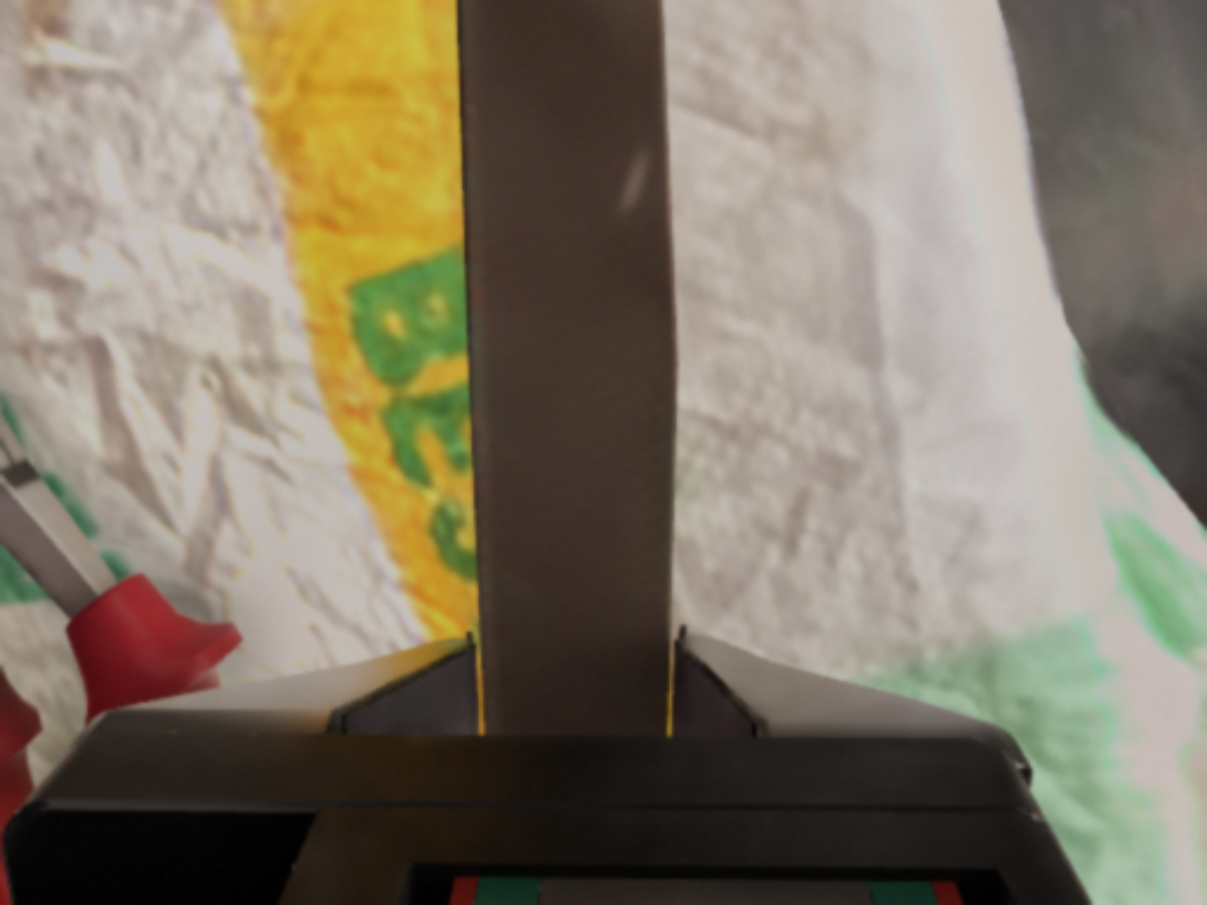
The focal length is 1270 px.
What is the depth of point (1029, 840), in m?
0.076
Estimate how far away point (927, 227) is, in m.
0.207
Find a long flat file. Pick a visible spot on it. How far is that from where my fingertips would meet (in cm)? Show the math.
Where the fingertips would meet: pixel (575, 681), depth ~ 16.8 cm
Long flat file: pixel (541, 413), depth ~ 14.8 cm
Ahead = object depth - fingertip depth = 14.8 - 16.8 = -2.0 cm
Right of the fingertips ~ -0.4 cm
Down from the fingertips ~ -3.5 cm
Distance = sqrt(ahead**2 + right**2 + down**2) = sqrt((-2.0)**2 + (-0.4)**2 + (-3.5)**2) = 4.1 cm
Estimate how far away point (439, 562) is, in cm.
22.7
